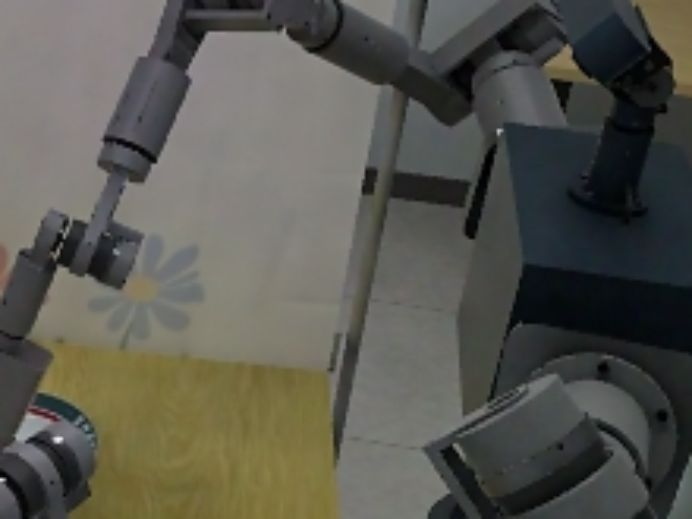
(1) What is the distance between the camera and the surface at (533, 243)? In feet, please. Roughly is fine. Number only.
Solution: 4
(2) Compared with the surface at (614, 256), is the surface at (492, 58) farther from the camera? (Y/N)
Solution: Y
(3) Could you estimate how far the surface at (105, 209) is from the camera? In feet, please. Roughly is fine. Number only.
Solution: 4
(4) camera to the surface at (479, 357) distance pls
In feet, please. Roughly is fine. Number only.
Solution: 4
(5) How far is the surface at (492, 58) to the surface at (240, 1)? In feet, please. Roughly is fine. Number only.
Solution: 1
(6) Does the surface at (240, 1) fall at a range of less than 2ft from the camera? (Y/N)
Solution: N
